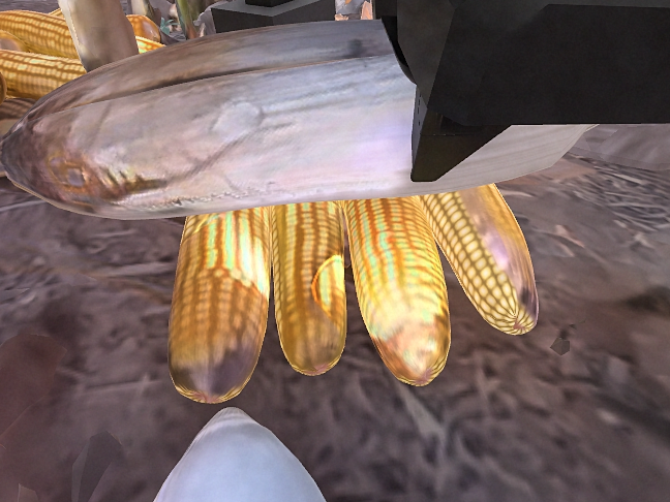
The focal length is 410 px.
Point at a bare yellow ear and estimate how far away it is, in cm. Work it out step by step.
Location: (311, 262)
Edge pixels: (274, 289), (345, 287)
Size in pixels = sqrt((345 - 274)^2 + (289 - 287)^2) = 71 px
Real size: about 3.9 cm
Depth = focal length * real size / size in pixels = 410 * 3.9 / 71 = 22.5 cm
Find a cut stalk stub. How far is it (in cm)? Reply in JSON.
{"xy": [81, 2], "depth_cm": 25.8}
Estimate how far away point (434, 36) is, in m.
0.073
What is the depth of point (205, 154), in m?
0.152
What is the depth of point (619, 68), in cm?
7.0
